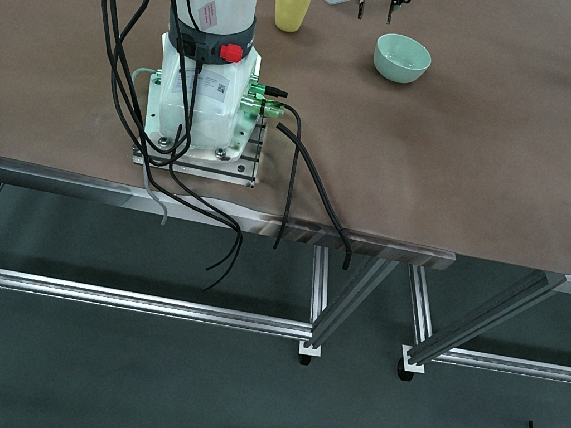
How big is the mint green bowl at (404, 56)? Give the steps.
Physical size ~ 11.1 cm
Opposite edges: (374, 50), (427, 68)
Apparent size = sqrt((427 - 374)**2 + (68 - 50)**2) = 56 px
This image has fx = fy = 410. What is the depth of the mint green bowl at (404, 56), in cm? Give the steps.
Distance from the camera = focal length * physical size / apparent size = 410 * 11.1 / 56 = 81.3 cm
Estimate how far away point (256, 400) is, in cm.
114.1
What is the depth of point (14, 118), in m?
0.589
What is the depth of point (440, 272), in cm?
153.1
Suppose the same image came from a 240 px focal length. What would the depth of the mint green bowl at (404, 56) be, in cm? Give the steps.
Distance from the camera = focal length * physical size / apparent size = 240 * 11.1 / 56 = 47.6 cm
